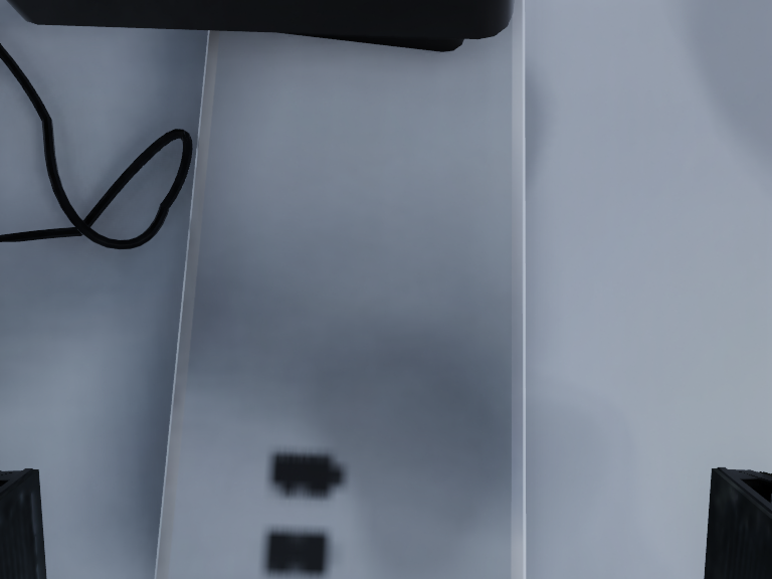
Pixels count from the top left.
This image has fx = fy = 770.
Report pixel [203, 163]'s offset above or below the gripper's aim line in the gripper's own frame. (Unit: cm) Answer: 5.4 cm up.
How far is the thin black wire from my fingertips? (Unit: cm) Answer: 11.0 cm.
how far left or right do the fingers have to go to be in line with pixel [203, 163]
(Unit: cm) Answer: 2.6 cm left.
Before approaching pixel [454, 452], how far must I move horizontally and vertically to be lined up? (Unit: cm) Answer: 1.9 cm right, 0.5 cm up.
